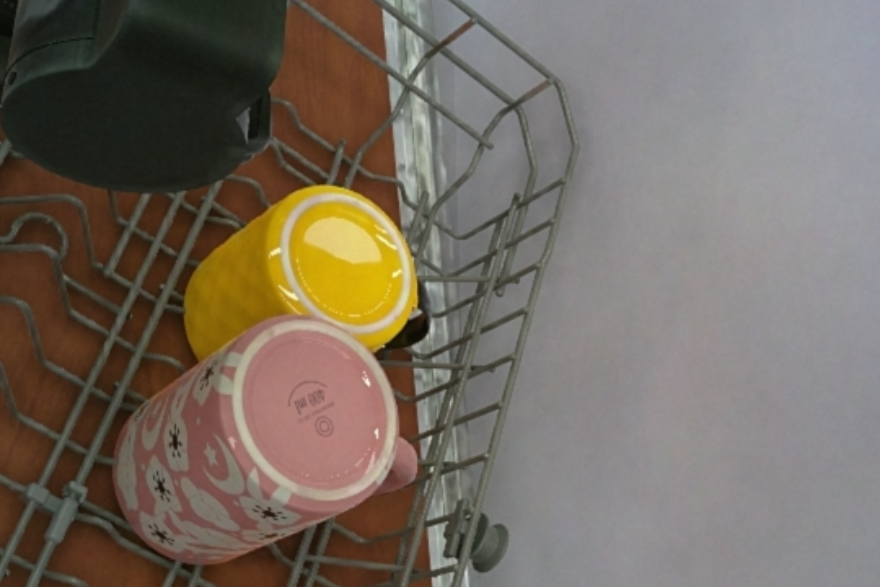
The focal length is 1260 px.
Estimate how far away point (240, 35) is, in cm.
26.6
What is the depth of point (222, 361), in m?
0.502
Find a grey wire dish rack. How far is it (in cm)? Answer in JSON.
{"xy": [460, 535], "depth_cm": 58.0}
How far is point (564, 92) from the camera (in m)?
0.710
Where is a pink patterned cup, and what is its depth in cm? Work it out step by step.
Pixel: (266, 454)
Edge pixels: (215, 351), (292, 533)
Apparent size = √((292 − 215)² + (533 − 351)²) = 198 px
Physical size ≈ 8.1 cm
Distance from the camera = focal length × physical size ÷ apparent size = 1260 × 8.1 ÷ 198 = 51.5 cm
